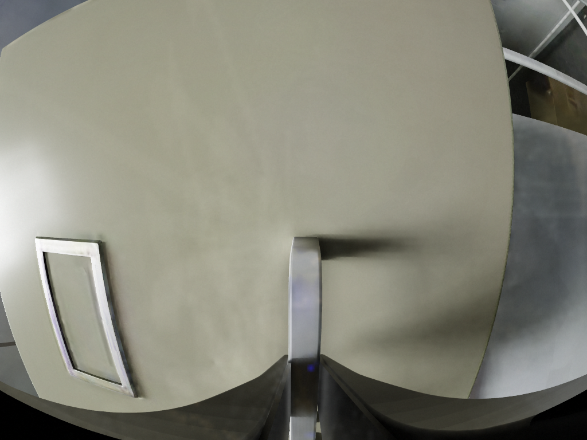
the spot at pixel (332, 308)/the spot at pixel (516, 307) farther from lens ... the spot at pixel (516, 307)
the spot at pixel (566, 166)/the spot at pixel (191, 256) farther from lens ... the spot at pixel (566, 166)
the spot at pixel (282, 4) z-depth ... 4 in
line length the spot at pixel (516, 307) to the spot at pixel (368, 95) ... 18 in
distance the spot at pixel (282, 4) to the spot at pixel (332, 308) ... 5 in
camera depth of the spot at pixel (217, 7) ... 4 in
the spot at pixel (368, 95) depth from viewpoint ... 4 in
